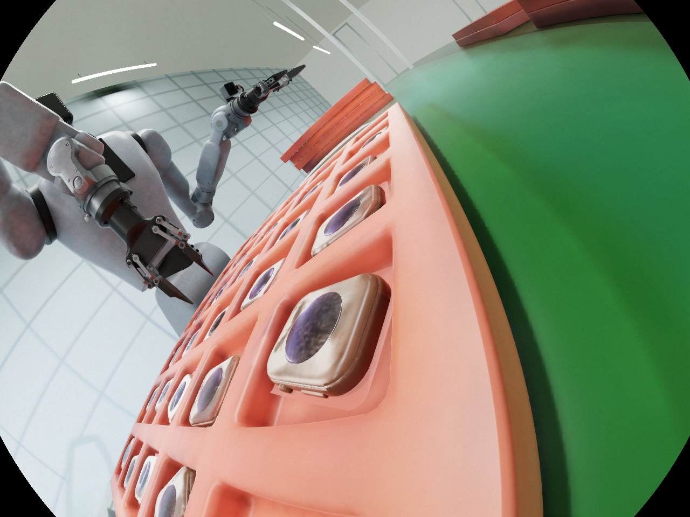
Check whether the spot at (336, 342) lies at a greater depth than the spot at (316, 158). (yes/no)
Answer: No.
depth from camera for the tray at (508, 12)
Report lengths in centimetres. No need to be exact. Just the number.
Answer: 30
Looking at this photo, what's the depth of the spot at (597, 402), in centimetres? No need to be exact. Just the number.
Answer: 3
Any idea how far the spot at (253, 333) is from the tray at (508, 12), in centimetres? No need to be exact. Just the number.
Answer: 68
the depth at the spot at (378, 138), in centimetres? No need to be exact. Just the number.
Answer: 20
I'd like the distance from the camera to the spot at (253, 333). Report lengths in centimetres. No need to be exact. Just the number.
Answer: 10
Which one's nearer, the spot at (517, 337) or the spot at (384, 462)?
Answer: spot at (384, 462)
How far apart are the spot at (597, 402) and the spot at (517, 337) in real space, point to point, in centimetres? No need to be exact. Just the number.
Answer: 3
